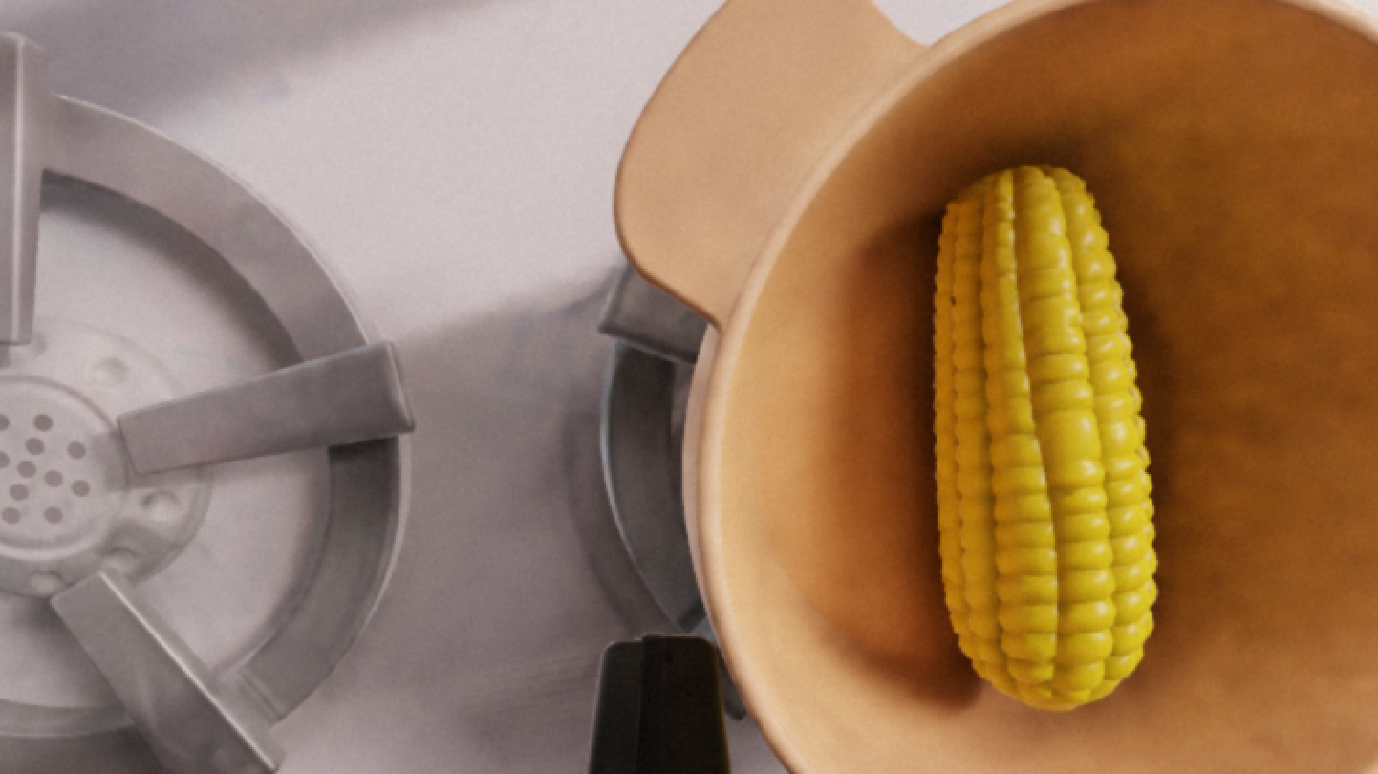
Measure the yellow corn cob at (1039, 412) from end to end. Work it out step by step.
Real size ~ 8.4 cm
Edges: (1026, 166), (1056, 710)
Size in pixels = sqrt((1056 - 1026)**2 + (710 - 166)**2) = 545 px
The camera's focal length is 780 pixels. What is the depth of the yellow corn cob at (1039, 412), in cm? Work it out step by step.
Distance = focal length * real size / size in pixels = 780 * 8.4 / 545 = 12.0 cm
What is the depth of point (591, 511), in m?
0.17
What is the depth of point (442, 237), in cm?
15.6
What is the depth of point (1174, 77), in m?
0.11
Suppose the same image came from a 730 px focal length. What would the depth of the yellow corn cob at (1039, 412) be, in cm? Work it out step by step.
Distance = focal length * real size / size in pixels = 730 * 8.4 / 545 = 11.3 cm
